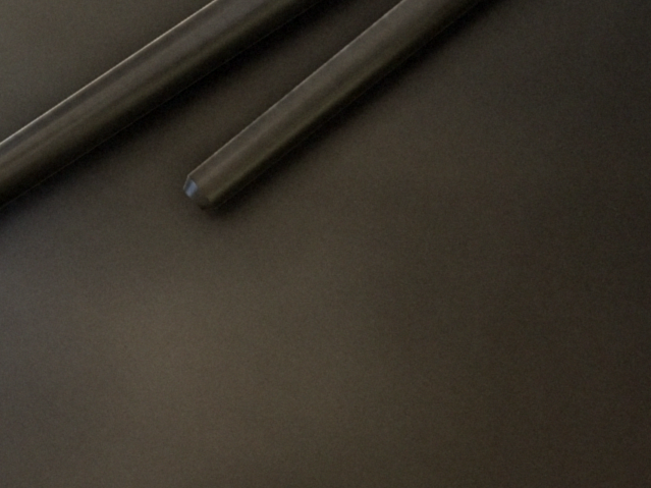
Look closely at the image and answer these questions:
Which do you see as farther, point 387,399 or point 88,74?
point 88,74

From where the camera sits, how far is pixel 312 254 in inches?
2.60

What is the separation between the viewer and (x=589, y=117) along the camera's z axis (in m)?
0.068

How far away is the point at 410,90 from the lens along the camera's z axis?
7.3cm

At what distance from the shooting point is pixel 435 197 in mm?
67

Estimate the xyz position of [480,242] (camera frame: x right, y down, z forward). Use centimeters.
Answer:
(2.4, 0.0, 6.4)

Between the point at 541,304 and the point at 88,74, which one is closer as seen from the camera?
the point at 541,304

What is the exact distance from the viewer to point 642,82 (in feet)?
0.225

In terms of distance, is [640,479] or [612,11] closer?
[640,479]

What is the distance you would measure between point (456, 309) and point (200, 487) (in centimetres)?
4.3

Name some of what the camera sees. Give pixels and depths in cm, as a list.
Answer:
- thin dark rod [243, 19]: 7.2 cm

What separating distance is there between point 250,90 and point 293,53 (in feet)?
0.036

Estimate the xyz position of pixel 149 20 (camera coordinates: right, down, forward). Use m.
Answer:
(-0.036, -0.045, 0.084)

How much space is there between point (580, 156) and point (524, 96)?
14mm

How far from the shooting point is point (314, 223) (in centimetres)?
6.7

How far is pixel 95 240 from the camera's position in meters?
0.071

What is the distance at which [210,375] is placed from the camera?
6.2 cm

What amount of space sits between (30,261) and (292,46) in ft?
0.196
